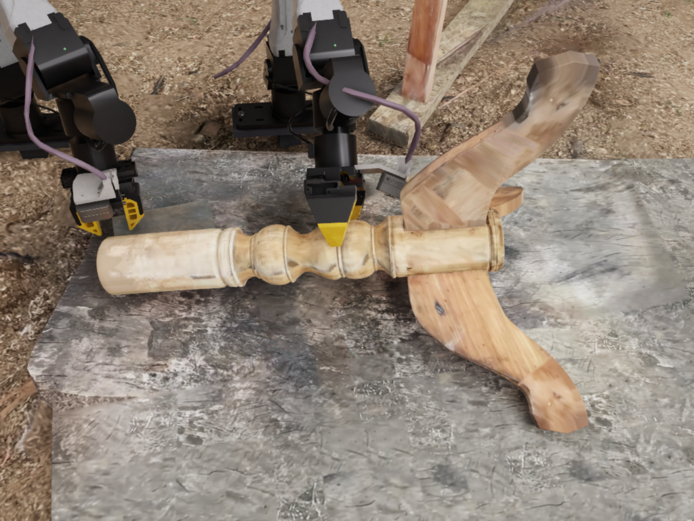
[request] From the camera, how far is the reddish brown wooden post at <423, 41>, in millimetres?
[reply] 1055
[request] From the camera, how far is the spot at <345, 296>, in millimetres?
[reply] 832
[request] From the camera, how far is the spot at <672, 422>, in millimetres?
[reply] 730
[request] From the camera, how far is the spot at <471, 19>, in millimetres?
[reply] 1380
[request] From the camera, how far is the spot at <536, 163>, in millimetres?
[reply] 1052
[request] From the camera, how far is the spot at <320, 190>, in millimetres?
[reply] 715
